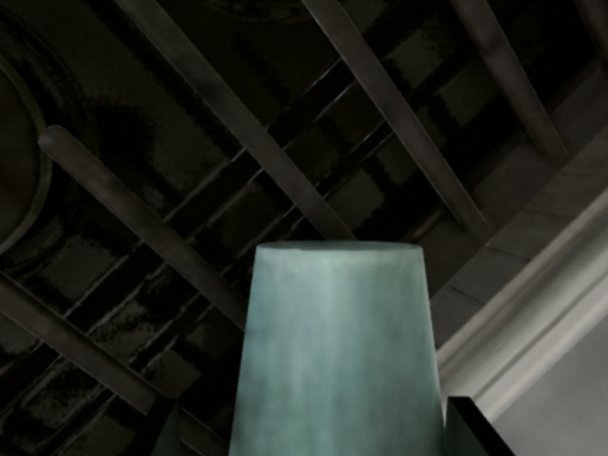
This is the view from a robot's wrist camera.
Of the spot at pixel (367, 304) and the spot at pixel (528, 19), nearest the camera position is the spot at pixel (367, 304).
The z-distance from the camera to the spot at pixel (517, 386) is 0.203 meters.
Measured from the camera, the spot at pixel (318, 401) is 0.098 meters away.
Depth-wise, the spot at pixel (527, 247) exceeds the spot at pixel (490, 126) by 0.074 meters.
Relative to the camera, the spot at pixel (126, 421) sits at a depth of 0.179 meters.
